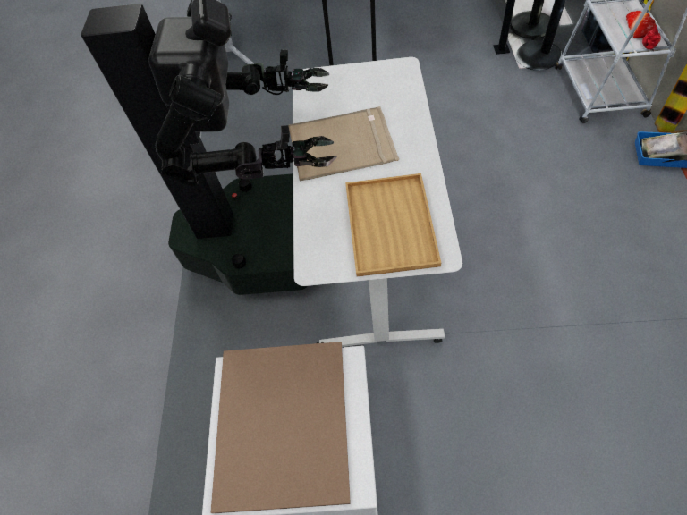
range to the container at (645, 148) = 3.03 m
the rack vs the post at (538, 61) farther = the post
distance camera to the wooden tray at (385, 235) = 1.91 m
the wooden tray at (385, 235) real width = 0.28 m
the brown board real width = 0.47 m
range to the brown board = 1.90 m
